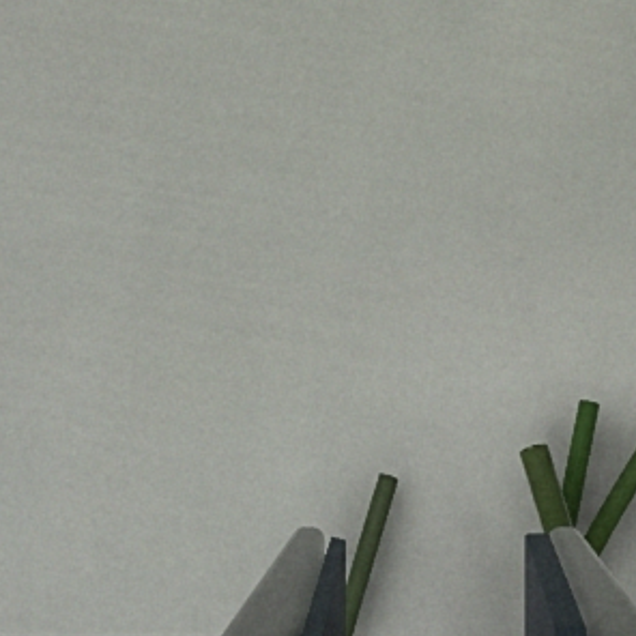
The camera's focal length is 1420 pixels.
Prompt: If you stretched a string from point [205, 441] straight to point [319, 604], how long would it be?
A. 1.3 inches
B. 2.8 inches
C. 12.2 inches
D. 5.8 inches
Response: D

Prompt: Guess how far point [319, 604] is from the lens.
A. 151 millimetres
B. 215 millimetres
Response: A

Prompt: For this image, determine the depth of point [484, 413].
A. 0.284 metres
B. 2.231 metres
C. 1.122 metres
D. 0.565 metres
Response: A

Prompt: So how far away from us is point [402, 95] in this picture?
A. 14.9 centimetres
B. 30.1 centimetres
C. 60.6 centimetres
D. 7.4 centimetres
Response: B

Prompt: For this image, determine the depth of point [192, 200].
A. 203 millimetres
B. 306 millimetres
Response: B

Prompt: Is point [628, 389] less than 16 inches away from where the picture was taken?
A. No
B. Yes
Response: B

